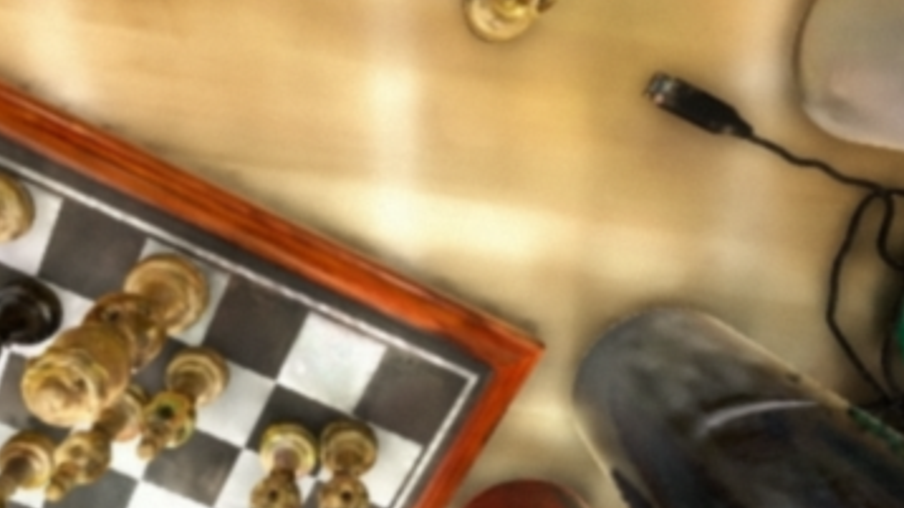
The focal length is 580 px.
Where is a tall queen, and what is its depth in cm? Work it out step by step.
Location: (127, 337)
Edge pixels: (88, 312), (143, 368)
Span in the image = sqrt((143 - 88)**2 + (368 - 312)**2) = 78 px
Actual span ~ 2.7 cm
Distance from the camera = focal length * actual span / span in the image = 580 * 2.7 / 78 = 20.1 cm
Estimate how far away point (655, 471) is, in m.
0.207
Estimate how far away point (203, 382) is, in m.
0.259
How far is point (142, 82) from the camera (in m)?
0.257
